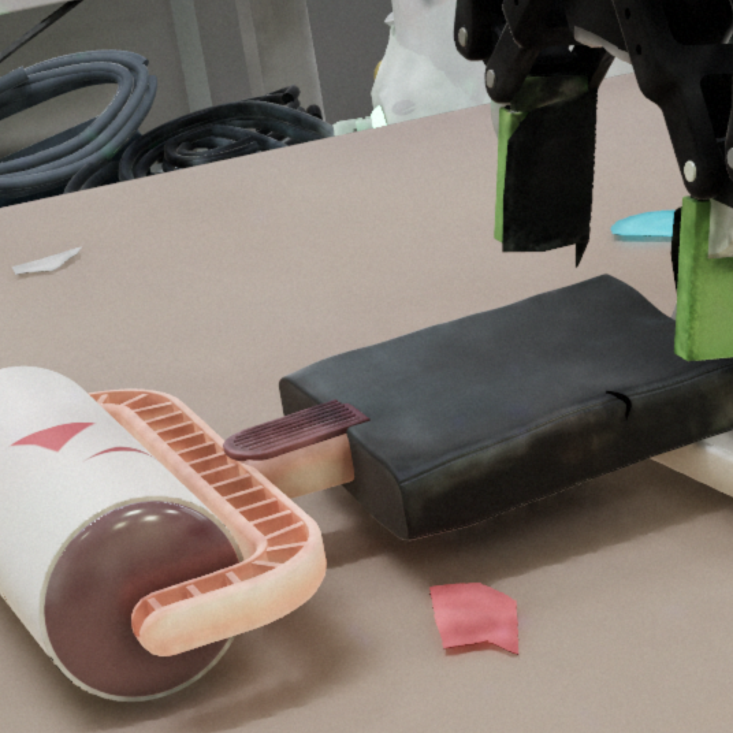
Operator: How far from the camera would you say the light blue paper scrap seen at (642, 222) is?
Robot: 34.1 in
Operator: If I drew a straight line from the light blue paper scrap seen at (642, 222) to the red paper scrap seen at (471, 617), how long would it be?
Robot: 10.2 in
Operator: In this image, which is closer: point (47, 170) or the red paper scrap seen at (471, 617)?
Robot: The red paper scrap seen at (471, 617)
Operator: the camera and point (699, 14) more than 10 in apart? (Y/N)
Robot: Y
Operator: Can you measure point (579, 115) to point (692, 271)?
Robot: 3.7 in
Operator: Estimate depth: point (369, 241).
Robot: 35.2 in
